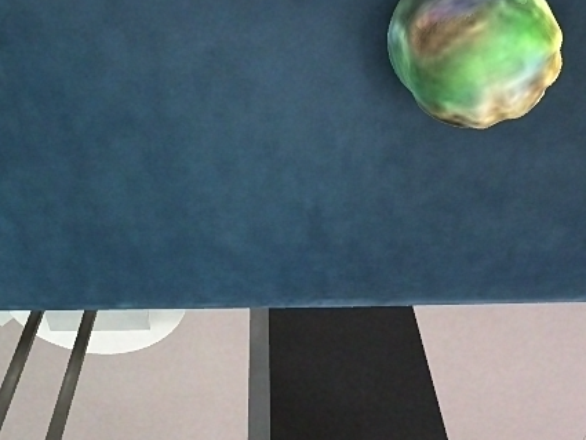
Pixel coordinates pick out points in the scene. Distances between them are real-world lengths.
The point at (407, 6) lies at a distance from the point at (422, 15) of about 0.7 in.
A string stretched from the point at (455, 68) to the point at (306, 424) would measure 13.1 in.
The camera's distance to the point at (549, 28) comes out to 9.5 in.
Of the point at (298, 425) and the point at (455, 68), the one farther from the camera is the point at (298, 425).
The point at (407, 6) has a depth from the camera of 10.4 in.
